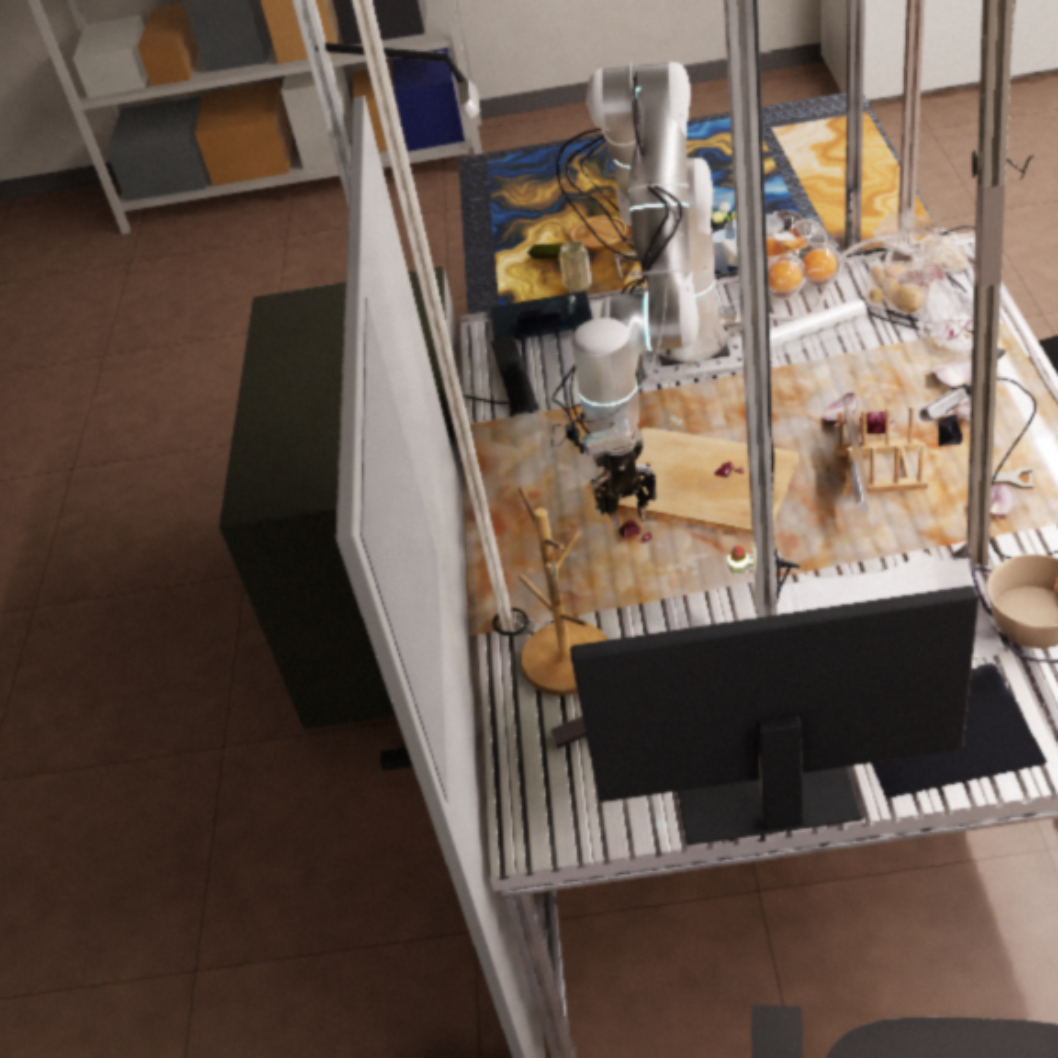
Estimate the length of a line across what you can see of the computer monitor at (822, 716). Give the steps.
Actual size ≈ 53.6 cm
Edge pixels: (589, 752), (967, 694)
Size in pixels = √((967 − 589)² + (752 − 694)²) = 382 px
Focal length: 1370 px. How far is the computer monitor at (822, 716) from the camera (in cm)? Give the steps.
Distance from the camera = focal length × actual size / size in pixels = 1370 × 53.6 / 382 = 192.2 cm
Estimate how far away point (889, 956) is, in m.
2.704
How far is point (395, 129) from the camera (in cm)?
179.2
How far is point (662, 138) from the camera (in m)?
2.302
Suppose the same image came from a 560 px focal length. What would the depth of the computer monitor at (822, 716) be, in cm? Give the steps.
Distance from the camera = focal length × actual size / size in pixels = 560 × 53.6 / 382 = 78.6 cm
